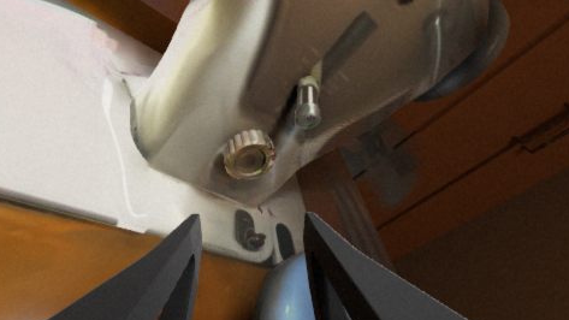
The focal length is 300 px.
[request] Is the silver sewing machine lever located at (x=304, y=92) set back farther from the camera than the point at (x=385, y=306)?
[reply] Yes
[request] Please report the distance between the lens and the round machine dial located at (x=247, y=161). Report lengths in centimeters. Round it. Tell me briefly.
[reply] The camera is 16 cm from the round machine dial located at (x=247, y=161).
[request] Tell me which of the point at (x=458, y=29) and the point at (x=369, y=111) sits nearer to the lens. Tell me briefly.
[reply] The point at (x=458, y=29) is nearer the lens.
